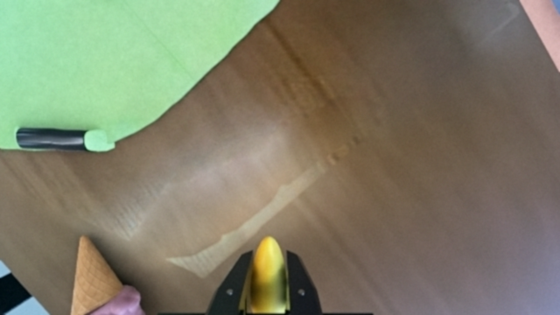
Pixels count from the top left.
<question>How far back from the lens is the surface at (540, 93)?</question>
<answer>15.3 cm</answer>
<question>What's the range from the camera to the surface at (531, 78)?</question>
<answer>15.2 cm</answer>
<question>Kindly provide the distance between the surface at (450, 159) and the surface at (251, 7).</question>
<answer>19.2 cm</answer>
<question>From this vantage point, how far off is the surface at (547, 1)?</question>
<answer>17.0 cm</answer>
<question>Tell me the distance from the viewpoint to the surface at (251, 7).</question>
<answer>14.6 cm</answer>
